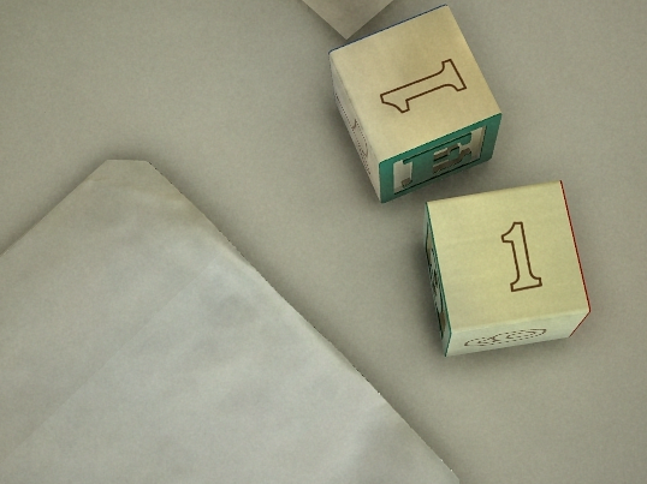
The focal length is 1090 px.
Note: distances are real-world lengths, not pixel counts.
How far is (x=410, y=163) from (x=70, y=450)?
10.3 cm

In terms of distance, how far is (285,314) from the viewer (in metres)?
0.257

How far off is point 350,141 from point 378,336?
0.051 meters

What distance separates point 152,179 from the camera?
0.887 feet

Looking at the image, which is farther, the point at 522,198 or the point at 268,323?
the point at 268,323

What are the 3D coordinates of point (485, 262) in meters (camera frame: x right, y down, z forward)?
(0.034, 0.004, 0.232)

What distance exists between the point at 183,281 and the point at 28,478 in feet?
0.190

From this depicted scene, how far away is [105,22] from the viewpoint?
0.288m

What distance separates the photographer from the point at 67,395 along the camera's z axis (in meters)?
0.255

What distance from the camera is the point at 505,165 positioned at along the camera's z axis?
0.270 meters

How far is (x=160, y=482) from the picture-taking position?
24.8cm

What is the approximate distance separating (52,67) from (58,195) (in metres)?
0.036

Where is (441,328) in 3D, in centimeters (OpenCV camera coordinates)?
(2.8, 2.0, 25.6)

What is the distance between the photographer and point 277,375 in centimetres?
25.3

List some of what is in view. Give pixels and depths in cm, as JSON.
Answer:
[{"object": "lettered cube", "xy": [386, 76], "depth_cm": 24.5}]

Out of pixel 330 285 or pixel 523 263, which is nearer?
pixel 523 263

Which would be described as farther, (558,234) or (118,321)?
(118,321)

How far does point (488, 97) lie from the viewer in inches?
9.54
